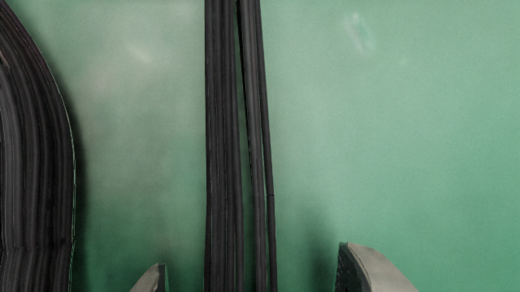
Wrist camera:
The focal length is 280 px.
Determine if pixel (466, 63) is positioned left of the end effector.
no
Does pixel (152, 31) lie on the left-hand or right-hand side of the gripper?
left
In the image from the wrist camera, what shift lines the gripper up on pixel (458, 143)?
right by 0.095 m; up by 0.042 m
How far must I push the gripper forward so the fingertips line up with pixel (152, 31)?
0.055 m
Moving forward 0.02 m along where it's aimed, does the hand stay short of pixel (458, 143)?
yes
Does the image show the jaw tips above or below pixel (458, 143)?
below
